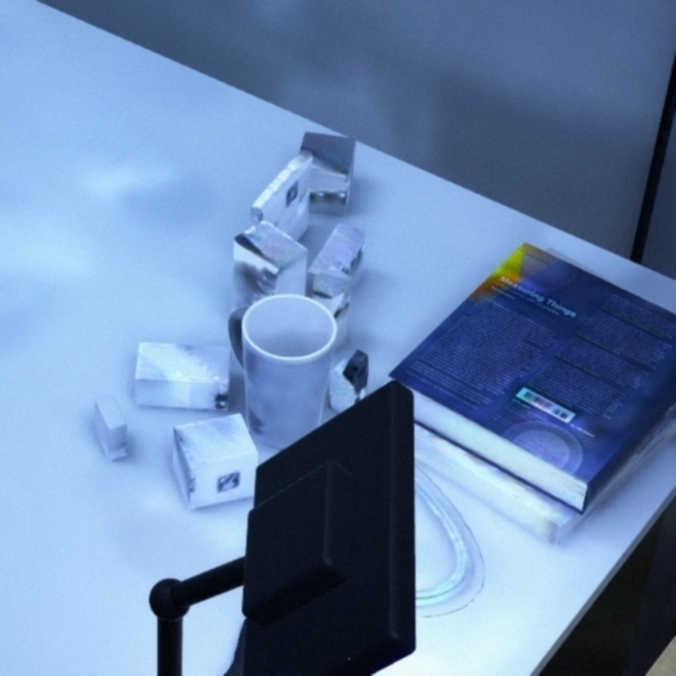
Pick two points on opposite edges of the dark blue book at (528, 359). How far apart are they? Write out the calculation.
Physical size ≈ 22.0 cm
Endpoints: (448, 316), (657, 430)
Size in pixels = √((657 - 448)² + (430 - 316)²) = 238 px
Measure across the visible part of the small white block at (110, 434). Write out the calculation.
Physical size ≈ 6.0 cm
Endpoints: (110, 395), (110, 459)
Size in pixels = 459 - 395 = 64 px
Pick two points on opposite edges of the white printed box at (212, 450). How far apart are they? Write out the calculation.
Physical size ≈ 7.7 cm
Endpoints: (207, 420), (223, 502)
Size in pixels = √((223 - 207)² + (502 - 420)²) = 84 px
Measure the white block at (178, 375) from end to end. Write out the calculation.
Physical size ≈ 9.0 cm
Endpoints: (134, 373), (229, 378)
Size in pixels = √((229 - 134)² + (378 - 373)²) = 95 px
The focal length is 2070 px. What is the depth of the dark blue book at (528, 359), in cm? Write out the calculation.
Depth = focal length × physical size / size in pixels = 2070 × 22.0 / 238 = 191.3 cm
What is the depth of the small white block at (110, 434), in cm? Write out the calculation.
Depth = focal length × physical size / size in pixels = 2070 × 6.0 / 64 = 194.1 cm
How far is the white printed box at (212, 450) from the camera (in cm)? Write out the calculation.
Depth = focal length × physical size / size in pixels = 2070 × 7.7 / 84 = 189.8 cm
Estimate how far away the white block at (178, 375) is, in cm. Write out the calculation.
Depth = focal length × physical size / size in pixels = 2070 × 9.0 / 95 = 196.1 cm
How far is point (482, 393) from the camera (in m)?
1.897
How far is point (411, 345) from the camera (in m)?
2.052
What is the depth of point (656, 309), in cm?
197.2
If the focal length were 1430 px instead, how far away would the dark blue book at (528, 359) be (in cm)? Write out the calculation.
Depth = focal length × physical size / size in pixels = 1430 × 22.0 / 238 = 132.2 cm
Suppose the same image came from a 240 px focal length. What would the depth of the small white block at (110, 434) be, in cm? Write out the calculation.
Depth = focal length × physical size / size in pixels = 240 × 6.0 / 64 = 22.5 cm
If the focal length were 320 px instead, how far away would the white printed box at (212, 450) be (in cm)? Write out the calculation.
Depth = focal length × physical size / size in pixels = 320 × 7.7 / 84 = 29.3 cm
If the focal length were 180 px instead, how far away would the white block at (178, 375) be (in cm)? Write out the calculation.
Depth = focal length × physical size / size in pixels = 180 × 9.0 / 95 = 17.1 cm
